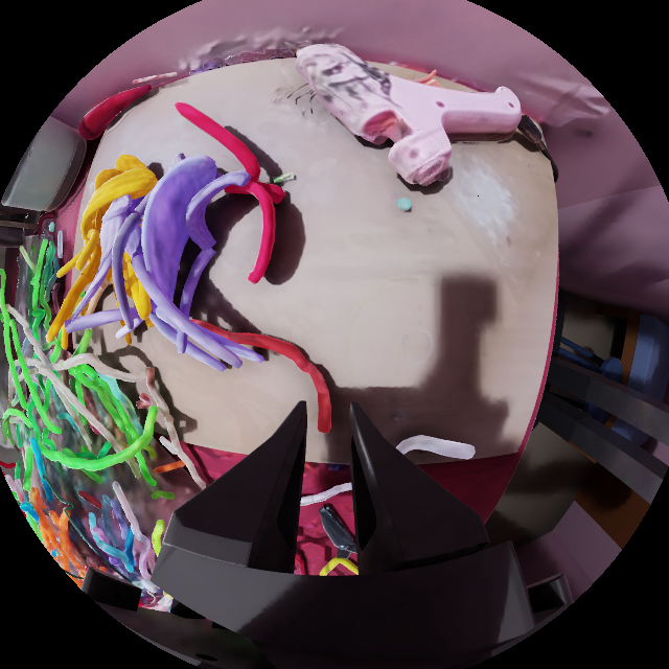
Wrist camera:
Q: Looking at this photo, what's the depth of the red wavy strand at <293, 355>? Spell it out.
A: one hundred fifteen millimetres
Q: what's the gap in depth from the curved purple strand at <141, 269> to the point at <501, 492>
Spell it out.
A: seventy-four millimetres
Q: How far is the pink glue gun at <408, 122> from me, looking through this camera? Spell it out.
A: seventy-five millimetres
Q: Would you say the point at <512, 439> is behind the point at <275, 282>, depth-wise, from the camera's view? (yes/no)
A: yes
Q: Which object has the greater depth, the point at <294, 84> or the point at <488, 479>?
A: the point at <488, 479>
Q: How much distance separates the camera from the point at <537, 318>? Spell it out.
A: one hundred twenty-one millimetres
